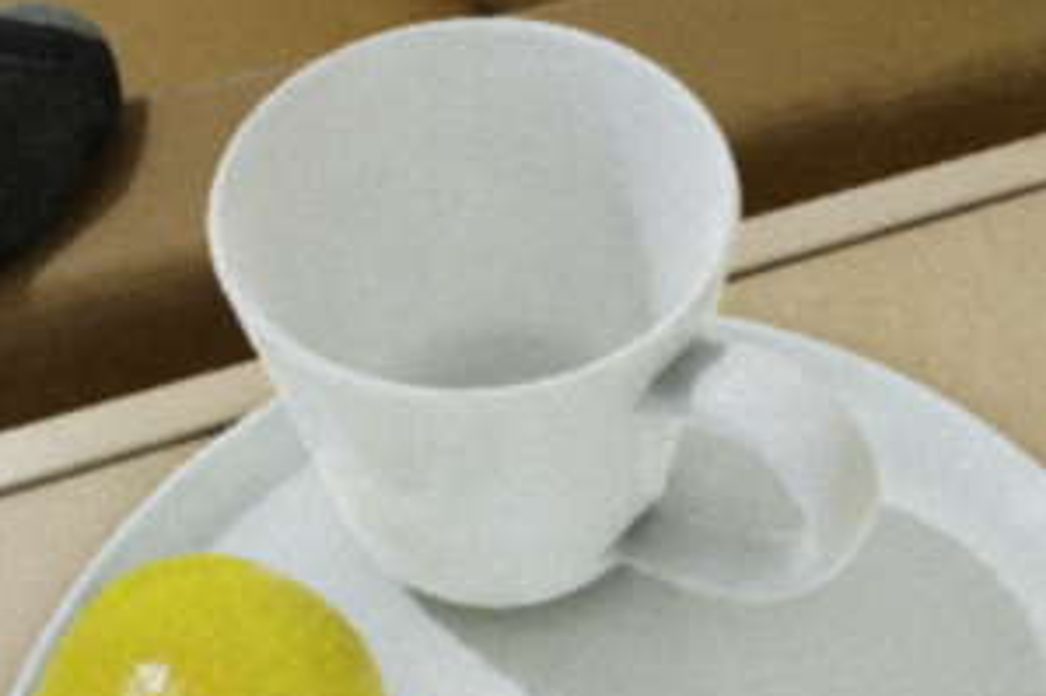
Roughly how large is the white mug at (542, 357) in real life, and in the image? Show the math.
Real size ≈ 12.0 cm
Endpoints: (388, 31), (644, 573)
Size in the image = √((644 - 388)² + (573 - 31)²) = 599 px
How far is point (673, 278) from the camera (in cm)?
22.3
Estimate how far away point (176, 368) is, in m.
0.40
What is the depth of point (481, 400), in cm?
16.2
